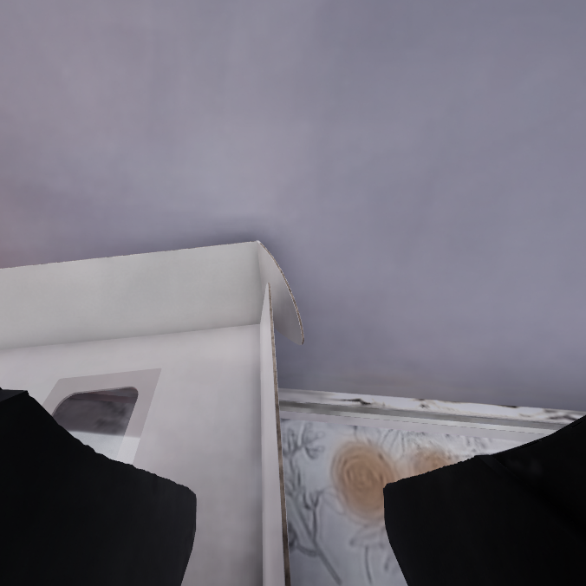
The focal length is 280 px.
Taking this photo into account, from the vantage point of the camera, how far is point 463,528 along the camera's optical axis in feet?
0.19

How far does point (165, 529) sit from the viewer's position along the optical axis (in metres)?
0.06

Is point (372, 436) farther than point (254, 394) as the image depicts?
Yes

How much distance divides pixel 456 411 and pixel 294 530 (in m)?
0.14

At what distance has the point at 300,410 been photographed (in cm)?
25.5

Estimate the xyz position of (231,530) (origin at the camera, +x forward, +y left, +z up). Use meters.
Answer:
(0.126, 0.026, -0.088)

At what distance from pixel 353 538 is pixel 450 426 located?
0.343 ft

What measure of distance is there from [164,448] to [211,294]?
0.09m

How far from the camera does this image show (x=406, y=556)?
0.262 feet

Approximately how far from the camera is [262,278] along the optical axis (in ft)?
0.62

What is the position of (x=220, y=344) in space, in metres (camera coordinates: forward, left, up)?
(0.191, 0.051, -0.030)

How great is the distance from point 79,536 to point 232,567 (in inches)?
4.20

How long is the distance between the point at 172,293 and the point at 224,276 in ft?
0.12

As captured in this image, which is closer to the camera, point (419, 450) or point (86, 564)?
point (86, 564)

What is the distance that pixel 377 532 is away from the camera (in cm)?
18.1

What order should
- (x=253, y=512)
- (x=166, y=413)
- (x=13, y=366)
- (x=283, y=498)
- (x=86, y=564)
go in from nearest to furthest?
(x=86, y=564) → (x=283, y=498) → (x=253, y=512) → (x=166, y=413) → (x=13, y=366)

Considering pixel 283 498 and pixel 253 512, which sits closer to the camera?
pixel 283 498

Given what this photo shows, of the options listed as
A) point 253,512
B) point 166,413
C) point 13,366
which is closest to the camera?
point 253,512

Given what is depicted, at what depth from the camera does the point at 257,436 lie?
15.0 cm

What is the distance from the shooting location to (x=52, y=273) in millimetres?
175

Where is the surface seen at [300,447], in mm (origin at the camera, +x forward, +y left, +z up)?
(211, -1, -97)

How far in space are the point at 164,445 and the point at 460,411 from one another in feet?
0.69

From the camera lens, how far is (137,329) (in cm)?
19.6
